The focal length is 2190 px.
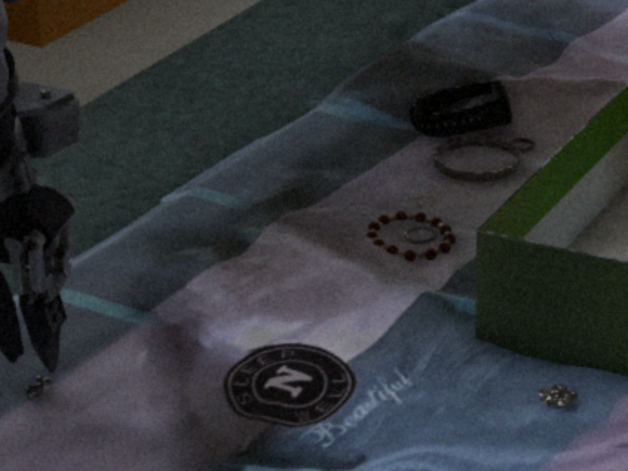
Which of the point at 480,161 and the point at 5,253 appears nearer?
the point at 5,253

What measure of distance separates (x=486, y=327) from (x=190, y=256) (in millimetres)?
208

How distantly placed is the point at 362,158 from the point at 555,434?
0.381 meters

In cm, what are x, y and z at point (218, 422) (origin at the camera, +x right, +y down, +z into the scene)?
(-5.2, 10.3, 120.3)

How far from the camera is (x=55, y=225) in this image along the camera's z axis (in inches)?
44.10

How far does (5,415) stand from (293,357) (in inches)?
6.67

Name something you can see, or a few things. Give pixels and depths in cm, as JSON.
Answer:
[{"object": "silver bangle", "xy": [444, 170], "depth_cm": 147.4}, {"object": "brown bead bracelet", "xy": [371, 228], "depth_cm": 139.6}, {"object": "black band watch", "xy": [428, 125], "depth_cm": 152.4}]

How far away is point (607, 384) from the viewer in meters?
1.221

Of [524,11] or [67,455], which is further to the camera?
[524,11]

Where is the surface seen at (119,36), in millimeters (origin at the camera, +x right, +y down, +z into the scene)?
(-272, -278, 3059)

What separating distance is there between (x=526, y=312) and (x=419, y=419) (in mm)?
100

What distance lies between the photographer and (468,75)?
1.594 meters

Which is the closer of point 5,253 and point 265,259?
point 5,253

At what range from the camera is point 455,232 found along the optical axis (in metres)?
1.395

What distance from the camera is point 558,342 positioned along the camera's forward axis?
1241mm

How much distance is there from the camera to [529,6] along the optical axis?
5.759ft

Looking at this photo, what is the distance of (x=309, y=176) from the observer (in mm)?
1474

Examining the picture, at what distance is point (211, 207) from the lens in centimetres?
143.8
